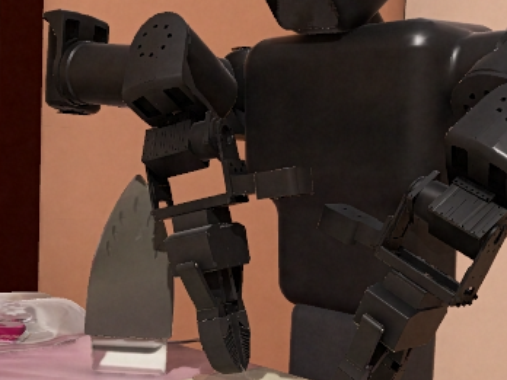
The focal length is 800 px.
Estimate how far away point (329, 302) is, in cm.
108.7
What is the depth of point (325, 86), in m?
1.023
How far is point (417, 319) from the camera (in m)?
0.769
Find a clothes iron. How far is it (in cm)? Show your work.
Position in the image: (142, 275)
Endpoints: (125, 373), (138, 174)
Size in the image = √((138 - 125)² + (373 - 174)²) = 199 px
True size ≈ 25.7 cm
Depth = focal length · true size / size in the image = 800 · 25.7 / 199 = 103.3 cm
